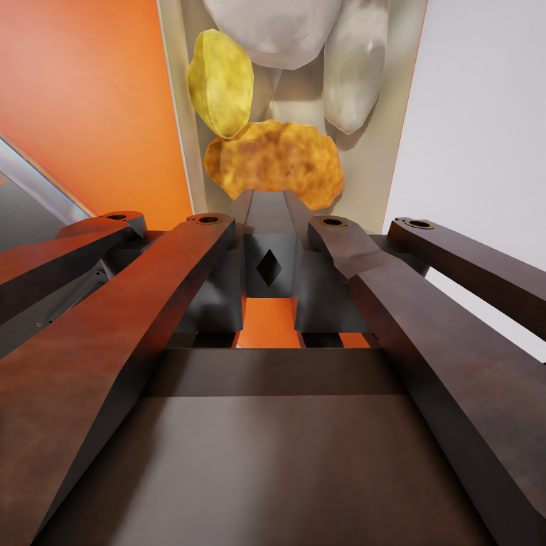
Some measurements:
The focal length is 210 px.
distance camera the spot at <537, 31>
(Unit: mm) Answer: 76
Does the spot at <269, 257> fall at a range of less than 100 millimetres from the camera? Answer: yep
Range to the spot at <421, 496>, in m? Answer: 0.014
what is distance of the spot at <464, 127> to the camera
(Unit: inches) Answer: 3.8
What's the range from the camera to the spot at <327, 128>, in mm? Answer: 154
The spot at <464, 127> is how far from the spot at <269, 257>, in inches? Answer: 4.3
